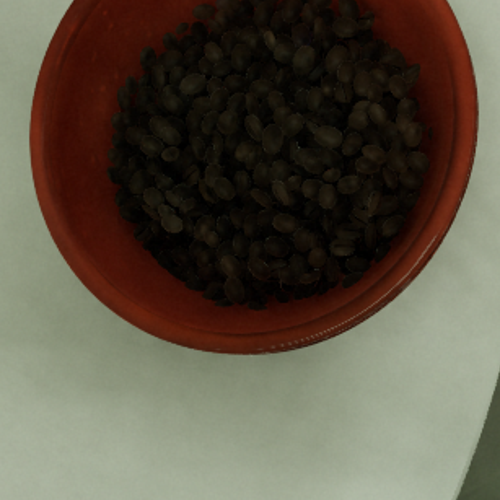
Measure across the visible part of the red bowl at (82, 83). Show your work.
Physical span: about 16.4 cm
Opposite edges: (29, 143), (473, 143)
Span in the image = 473 - 29 = 444 px
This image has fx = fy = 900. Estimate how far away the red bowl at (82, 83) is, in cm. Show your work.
Distance = focal length * physical span / span in the image = 900 * 16.4 / 444 = 33.2 cm
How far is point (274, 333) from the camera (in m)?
0.322
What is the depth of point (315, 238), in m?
0.343
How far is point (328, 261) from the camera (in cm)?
34.3
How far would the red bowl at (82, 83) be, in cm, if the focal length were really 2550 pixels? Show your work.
Distance = focal length * physical span / span in the image = 2550 * 16.4 / 444 = 94.2 cm
